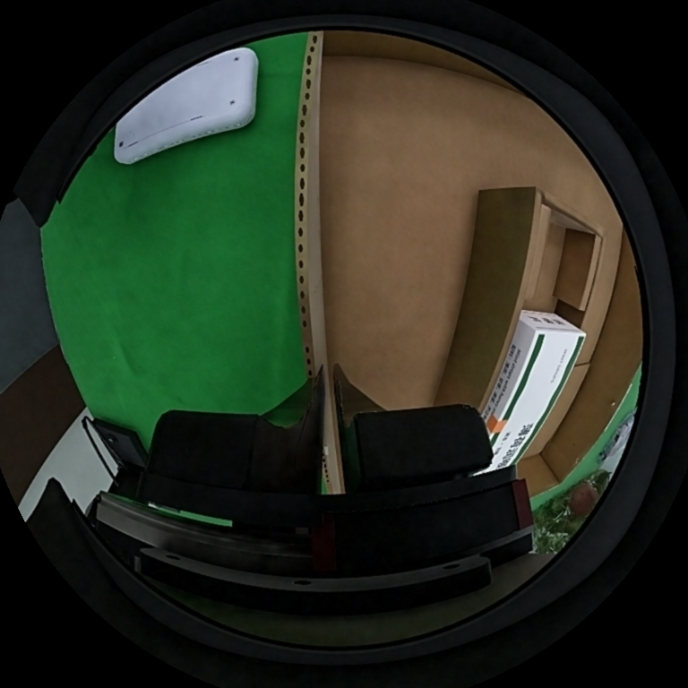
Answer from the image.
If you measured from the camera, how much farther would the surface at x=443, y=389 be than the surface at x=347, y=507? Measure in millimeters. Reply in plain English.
Depth difference is 165 millimetres.

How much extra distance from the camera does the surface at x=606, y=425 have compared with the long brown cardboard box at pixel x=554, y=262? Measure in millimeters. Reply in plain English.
The surface at x=606, y=425 is farther by 49 millimetres.

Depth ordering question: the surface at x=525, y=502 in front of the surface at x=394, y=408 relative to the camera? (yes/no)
yes

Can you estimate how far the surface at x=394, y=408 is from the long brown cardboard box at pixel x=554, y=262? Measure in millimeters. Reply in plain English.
That's roughly 175 millimetres.

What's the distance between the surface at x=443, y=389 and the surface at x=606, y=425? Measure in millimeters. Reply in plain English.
About 253 millimetres.

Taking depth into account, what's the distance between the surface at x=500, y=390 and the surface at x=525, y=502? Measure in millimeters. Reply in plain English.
Roughly 129 millimetres.

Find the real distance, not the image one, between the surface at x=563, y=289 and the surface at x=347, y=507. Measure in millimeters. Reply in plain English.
About 193 millimetres apart.

